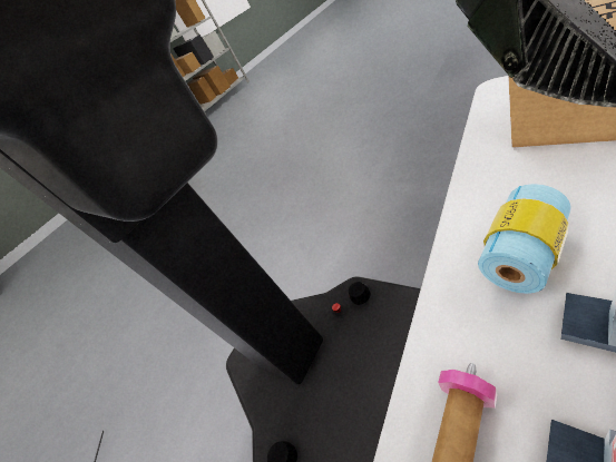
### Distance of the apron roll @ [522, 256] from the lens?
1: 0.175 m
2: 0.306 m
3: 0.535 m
2

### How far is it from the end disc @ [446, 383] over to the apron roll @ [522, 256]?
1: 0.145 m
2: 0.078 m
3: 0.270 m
1

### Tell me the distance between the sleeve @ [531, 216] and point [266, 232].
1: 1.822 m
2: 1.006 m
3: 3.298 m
1

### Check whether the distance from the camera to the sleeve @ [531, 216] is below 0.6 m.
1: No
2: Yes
2

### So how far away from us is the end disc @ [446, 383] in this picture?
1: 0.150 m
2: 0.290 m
2

